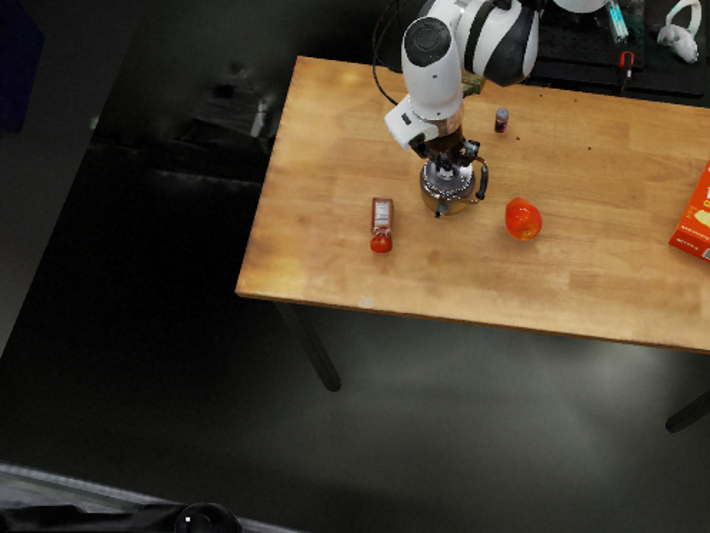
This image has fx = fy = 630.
Q1. depth from camera for the spot at pixel x=327, y=87
A1. The camera is 1.51 m from the spot at pixel x=327, y=87.

Q2. 0.5 m — is the kettle at x=440, y=203 closer than that to the camera? True or false?
A2. False

Q3. So how far away from us is the spot at pixel x=273, y=279 in this picture?
A3. Approximately 1.30 m.

Q4. What depth would a depth sensor at the camera report for the spot at pixel x=667, y=279?
A4. 1.19 m from the camera.

Q5. How far does the kettle at x=440, y=203 sit from the spot at pixel x=560, y=229?
A5. About 0.26 m, straight-line.

